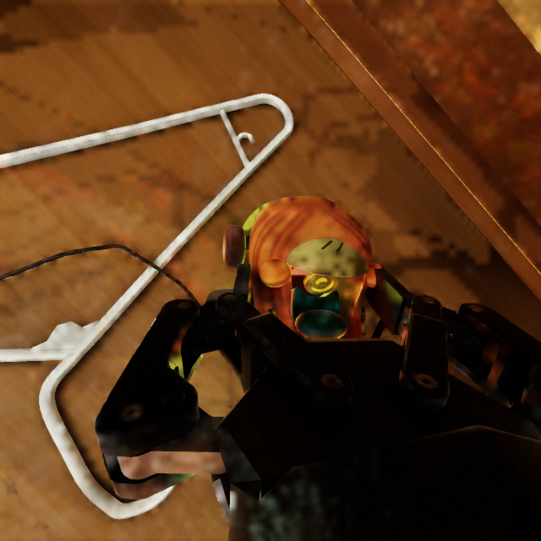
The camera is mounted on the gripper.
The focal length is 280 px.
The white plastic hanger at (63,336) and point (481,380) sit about 0.215 metres from each other.
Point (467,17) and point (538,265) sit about 0.221 metres from each other.
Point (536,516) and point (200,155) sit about 0.231 metres from each other.
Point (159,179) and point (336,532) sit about 0.213 metres from each other.
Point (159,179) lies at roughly 0.203 metres from the camera.
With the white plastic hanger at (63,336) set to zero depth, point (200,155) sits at 0.047 metres.
